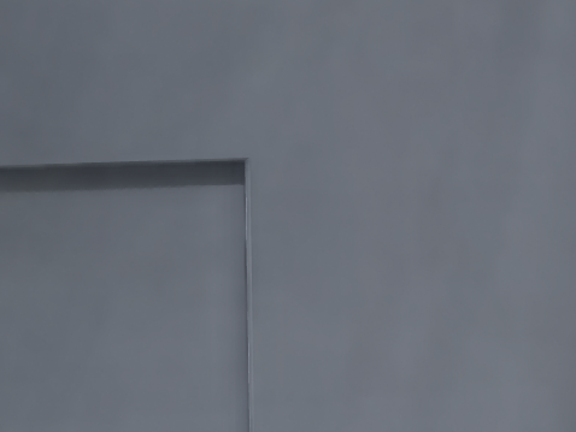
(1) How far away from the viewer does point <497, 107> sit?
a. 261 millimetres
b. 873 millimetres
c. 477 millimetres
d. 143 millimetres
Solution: c.
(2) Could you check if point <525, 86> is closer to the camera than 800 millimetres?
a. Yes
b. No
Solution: a.
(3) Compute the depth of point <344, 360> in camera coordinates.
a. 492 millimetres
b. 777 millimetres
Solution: a.
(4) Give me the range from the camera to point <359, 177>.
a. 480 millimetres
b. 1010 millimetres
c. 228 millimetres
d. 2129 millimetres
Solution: a.
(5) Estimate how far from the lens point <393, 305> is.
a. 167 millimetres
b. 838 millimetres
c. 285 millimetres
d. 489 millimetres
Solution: d.
